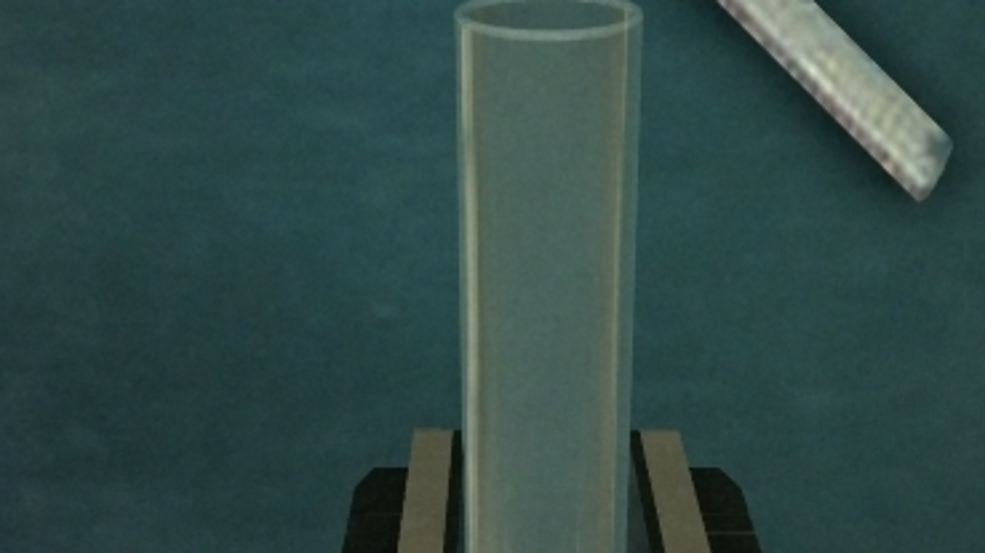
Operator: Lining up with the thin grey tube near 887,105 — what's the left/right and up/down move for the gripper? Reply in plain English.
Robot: 7.6 centimetres to the right and 1.6 centimetres up in the gripper frame.
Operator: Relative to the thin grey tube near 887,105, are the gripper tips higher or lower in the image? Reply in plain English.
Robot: In the image, the gripper tips appear lower than the thin grey tube near 887,105.
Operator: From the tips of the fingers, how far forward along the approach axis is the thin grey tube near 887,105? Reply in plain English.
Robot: Roughly 13.2 centimetres ahead of the tips.
